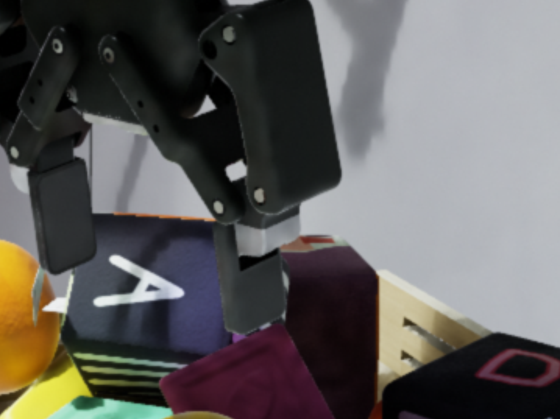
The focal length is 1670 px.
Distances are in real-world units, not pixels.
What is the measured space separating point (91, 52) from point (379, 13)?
1037 millimetres

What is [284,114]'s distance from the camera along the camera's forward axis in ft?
1.551

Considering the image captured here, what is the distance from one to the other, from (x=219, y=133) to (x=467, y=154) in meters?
0.957

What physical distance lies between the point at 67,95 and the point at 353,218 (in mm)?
1084

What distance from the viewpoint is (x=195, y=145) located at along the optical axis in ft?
1.620

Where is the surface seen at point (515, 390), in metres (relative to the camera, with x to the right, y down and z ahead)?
(0.091, 0.070, 0.652)

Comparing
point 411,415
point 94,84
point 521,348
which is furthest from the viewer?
point 521,348

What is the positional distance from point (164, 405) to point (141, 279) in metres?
0.065

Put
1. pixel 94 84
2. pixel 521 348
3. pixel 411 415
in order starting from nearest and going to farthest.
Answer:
pixel 94 84 → pixel 411 415 → pixel 521 348

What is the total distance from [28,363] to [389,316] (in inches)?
8.76

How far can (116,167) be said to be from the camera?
6.842 ft

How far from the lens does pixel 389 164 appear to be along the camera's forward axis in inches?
60.89

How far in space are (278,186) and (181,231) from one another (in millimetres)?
238

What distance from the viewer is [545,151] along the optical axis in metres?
1.349

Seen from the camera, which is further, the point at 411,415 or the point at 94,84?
the point at 411,415

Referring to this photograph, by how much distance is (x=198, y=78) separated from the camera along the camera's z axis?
50.8cm

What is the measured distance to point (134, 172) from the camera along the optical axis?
2.038 m

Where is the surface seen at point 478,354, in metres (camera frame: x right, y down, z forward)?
(0.082, 0.060, 0.692)

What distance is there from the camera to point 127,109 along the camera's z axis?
0.515m

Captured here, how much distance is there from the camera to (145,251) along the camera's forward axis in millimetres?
708

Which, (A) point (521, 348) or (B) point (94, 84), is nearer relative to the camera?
(B) point (94, 84)

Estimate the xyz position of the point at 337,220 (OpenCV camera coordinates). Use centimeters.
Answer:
(5.6, 1.1, 163.5)
